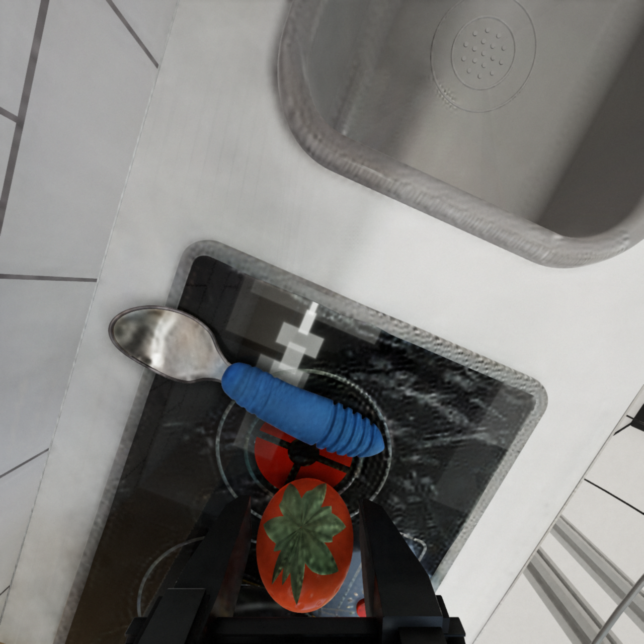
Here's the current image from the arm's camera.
With respect to the fingers, the spot at <444, 548> is located on the right.
The hand is nearer to either the spot at <408, 392> or the spot at <398, 38>, and that one is the spot at <408, 392>.
